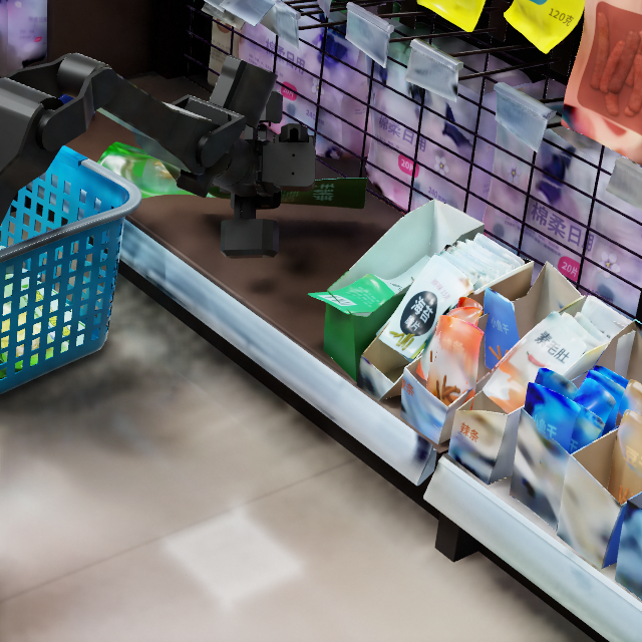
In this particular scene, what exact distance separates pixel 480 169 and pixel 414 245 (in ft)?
0.562

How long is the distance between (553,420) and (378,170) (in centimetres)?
68.5

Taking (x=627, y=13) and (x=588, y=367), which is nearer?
(x=627, y=13)

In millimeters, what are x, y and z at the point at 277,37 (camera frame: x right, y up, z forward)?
(-57, 368, 2256)

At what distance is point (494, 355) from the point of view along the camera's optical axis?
70.20 inches

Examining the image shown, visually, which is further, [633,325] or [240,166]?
[240,166]

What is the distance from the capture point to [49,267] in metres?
1.911

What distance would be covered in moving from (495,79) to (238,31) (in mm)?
473

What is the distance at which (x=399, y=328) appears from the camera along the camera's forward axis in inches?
69.40

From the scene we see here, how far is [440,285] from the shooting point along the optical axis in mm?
1754

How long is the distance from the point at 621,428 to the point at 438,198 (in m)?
0.575

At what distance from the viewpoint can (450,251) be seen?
179.7cm

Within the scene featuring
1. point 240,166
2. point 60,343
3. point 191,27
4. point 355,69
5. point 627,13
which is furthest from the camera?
point 191,27

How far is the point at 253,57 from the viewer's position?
231.5 cm

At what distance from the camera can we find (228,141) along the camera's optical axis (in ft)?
5.781

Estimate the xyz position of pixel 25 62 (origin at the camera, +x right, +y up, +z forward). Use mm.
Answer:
(-412, 361, 2424)

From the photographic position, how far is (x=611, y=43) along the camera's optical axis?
1557 mm
